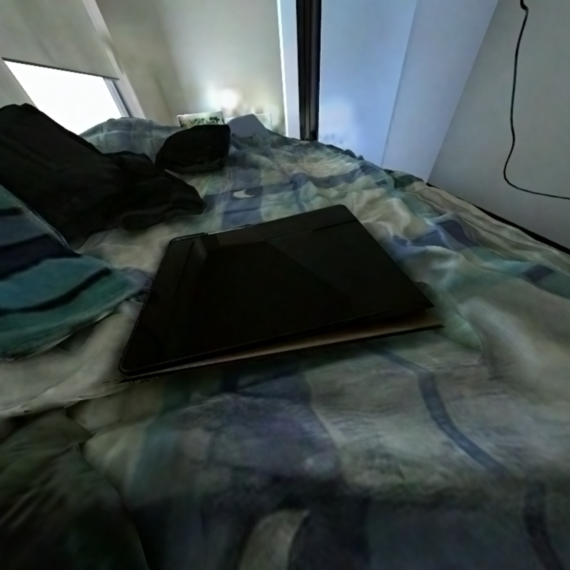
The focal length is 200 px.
Guess how far the tablet at pixel (319,270) is from the lens.
Approximately 23.3 cm.
Is the separation between the surface at (480,283) and the camera under 39 cm?
Yes.
I'd like to know which is nearer the camera: the surface at (499,230) or the surface at (80,552).
The surface at (80,552).
Is the surface at (438,195) nearer to the camera than the surface at (261,360), or the other way round?
The surface at (261,360).
How far off is the surface at (157,521) from whoever took this picture?
Approximately 10.6 cm.
